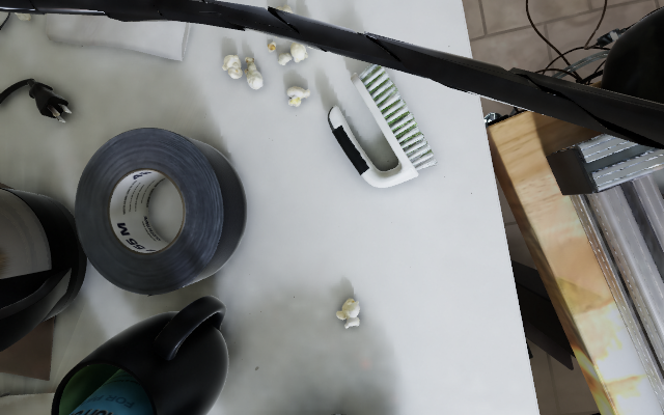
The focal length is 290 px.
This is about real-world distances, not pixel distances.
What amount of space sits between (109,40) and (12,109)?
0.160 m

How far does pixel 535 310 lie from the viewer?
51.0 centimetres

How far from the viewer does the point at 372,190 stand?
28.3cm

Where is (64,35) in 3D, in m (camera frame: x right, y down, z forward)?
(-0.299, -0.192, 0.326)

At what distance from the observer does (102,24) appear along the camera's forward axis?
0.312 meters

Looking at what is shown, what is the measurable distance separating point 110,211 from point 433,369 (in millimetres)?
339

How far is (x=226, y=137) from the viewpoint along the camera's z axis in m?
0.306

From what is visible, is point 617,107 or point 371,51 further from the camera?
point 371,51

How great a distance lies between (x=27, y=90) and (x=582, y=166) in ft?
1.881

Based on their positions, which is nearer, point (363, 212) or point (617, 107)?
point (617, 107)

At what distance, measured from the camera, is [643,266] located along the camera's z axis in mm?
214

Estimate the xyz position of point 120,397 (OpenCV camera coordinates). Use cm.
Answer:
(-14.5, 13.1, 20.1)

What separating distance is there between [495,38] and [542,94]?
44.10 inches

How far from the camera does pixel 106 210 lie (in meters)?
0.274

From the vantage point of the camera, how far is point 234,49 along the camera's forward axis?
0.998 feet

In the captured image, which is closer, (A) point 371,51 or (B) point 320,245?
(A) point 371,51

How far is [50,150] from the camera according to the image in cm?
34.0
